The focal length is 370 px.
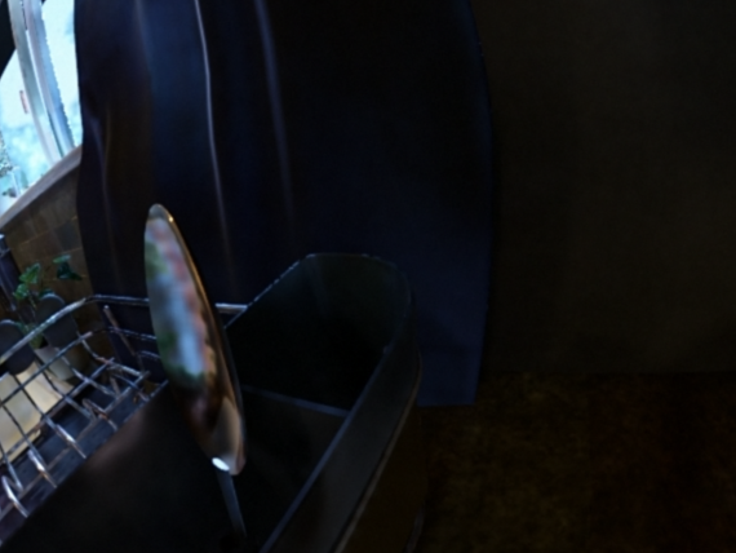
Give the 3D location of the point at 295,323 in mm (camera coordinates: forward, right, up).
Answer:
(144, -29, -19)

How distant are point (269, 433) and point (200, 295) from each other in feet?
0.154

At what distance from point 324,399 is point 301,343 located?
0.106 ft

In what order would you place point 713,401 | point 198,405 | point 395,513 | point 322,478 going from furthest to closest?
point 713,401 → point 395,513 → point 198,405 → point 322,478

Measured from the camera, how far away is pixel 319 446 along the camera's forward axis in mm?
89

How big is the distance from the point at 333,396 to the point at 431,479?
97 millimetres

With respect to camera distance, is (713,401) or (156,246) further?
(713,401)

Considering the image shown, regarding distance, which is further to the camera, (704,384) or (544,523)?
(704,384)

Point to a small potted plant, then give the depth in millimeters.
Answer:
(30, 278), 320 millimeters

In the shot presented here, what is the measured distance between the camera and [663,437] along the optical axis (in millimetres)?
175

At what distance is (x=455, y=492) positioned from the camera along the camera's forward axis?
191 millimetres

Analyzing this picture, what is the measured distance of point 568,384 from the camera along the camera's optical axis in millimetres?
243

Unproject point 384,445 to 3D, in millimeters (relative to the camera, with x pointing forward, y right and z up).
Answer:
(97, 5, -47)

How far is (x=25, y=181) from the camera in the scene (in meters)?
0.549

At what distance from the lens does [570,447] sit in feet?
0.643

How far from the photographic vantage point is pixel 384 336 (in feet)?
0.498

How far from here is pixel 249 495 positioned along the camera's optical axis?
11.3cm

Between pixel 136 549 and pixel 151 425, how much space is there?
0.040 meters

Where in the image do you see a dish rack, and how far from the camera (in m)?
(67, 421), 0.284 m

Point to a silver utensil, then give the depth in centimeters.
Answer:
[208, 417], 8.3 centimeters
